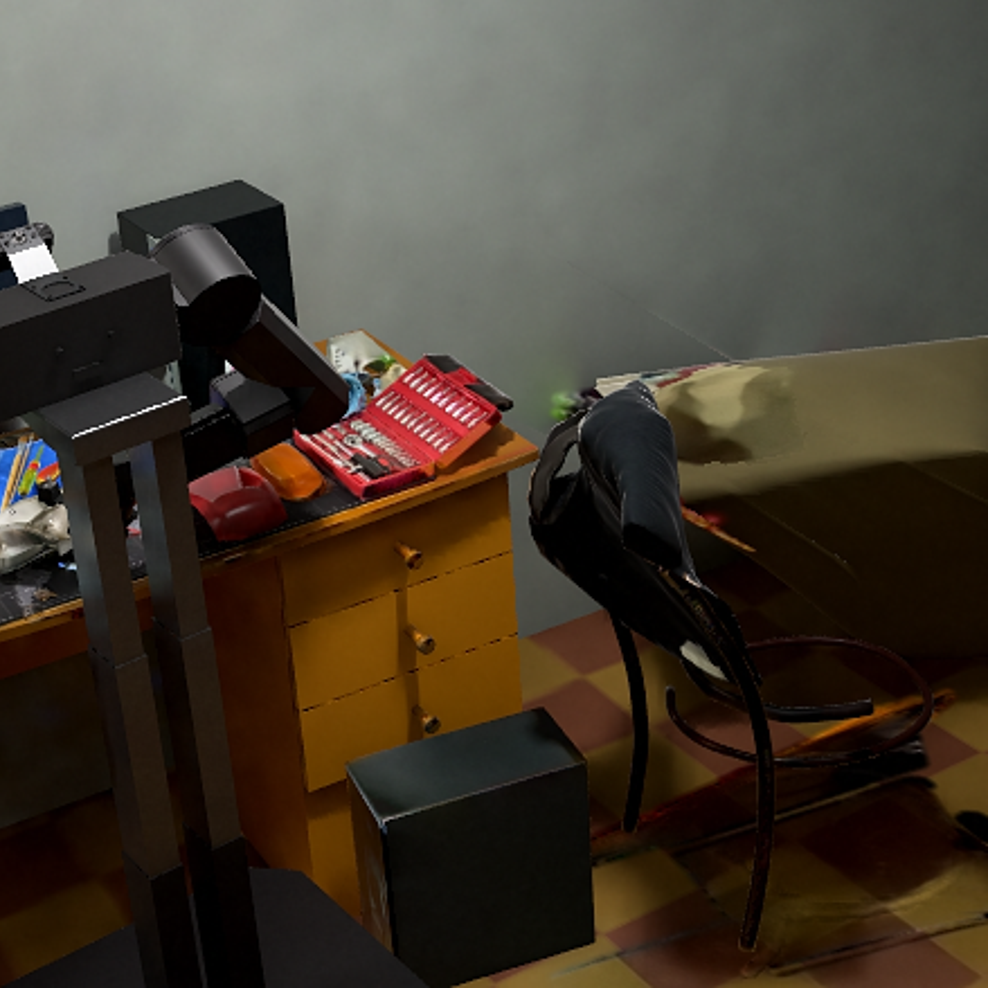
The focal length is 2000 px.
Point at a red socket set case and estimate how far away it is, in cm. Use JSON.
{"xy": [361, 487], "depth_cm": 303.7}
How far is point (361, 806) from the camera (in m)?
3.138
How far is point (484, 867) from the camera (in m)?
3.136
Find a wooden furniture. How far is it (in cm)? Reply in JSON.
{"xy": [469, 602], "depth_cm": 322.7}
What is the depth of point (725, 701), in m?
3.109
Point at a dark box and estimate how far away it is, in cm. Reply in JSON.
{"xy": [426, 811], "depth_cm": 305.6}
